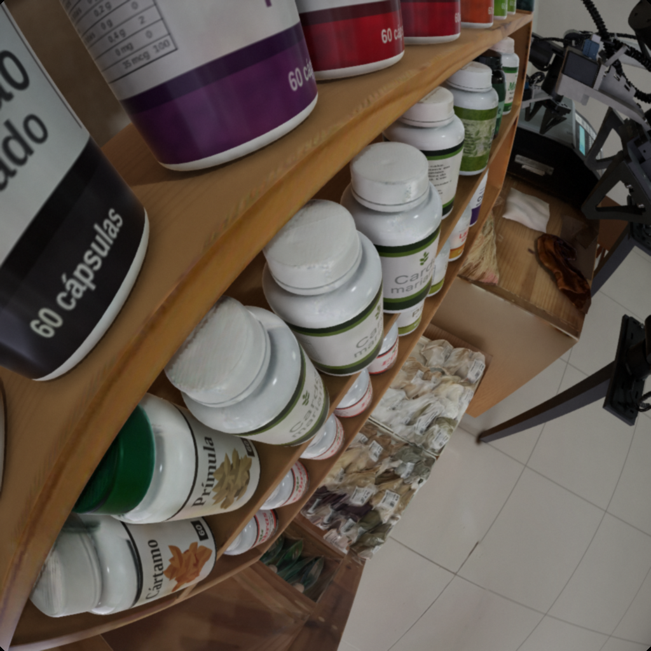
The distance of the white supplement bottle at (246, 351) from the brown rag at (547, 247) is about 790 mm.
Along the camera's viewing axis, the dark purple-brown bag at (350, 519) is 666 mm out.
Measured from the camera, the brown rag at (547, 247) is 621 mm away.
